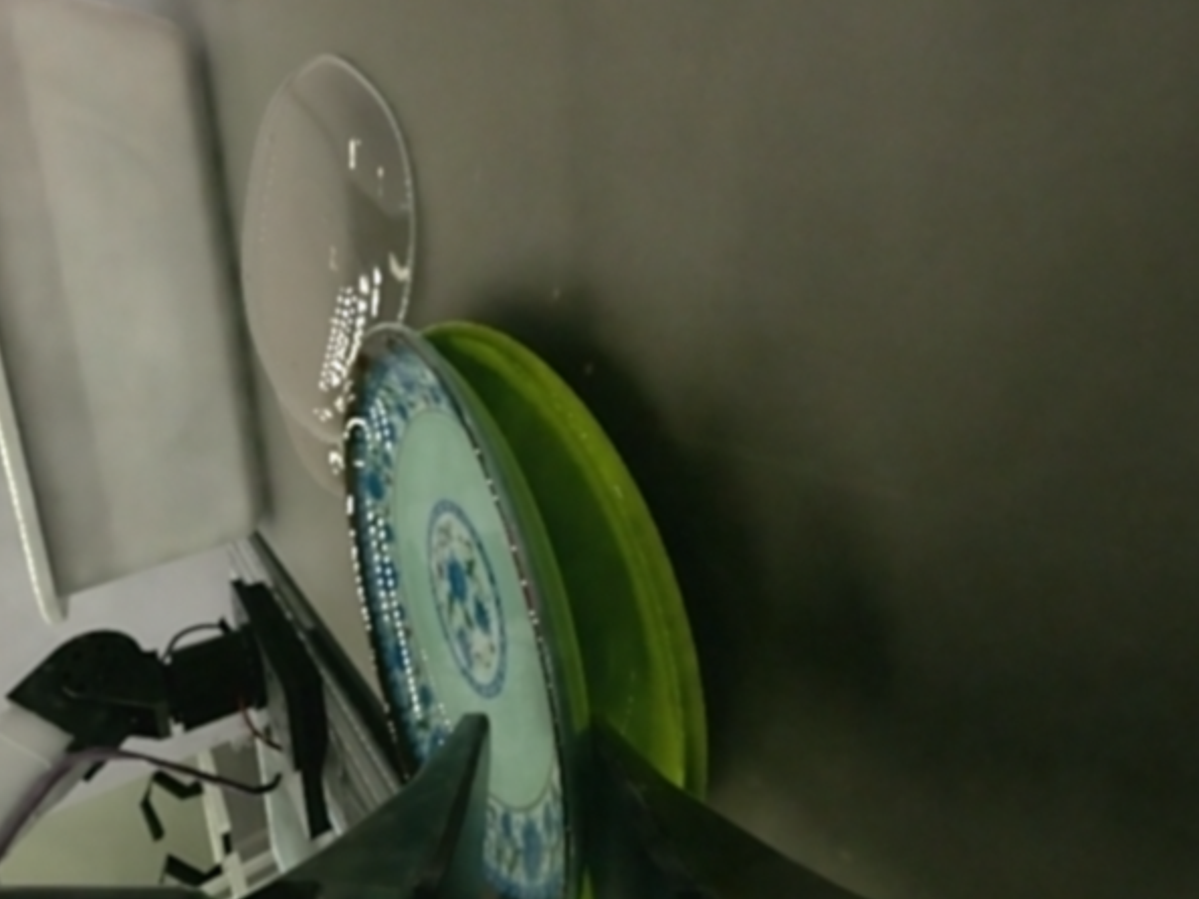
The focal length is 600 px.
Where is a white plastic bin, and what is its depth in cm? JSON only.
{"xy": [114, 380], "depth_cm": 39.8}
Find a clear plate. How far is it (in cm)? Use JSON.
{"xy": [340, 239], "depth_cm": 20.1}
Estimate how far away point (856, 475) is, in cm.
9.3
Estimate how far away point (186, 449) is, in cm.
43.1
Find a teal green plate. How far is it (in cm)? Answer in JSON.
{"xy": [416, 419], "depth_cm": 17.4}
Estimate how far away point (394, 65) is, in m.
0.193
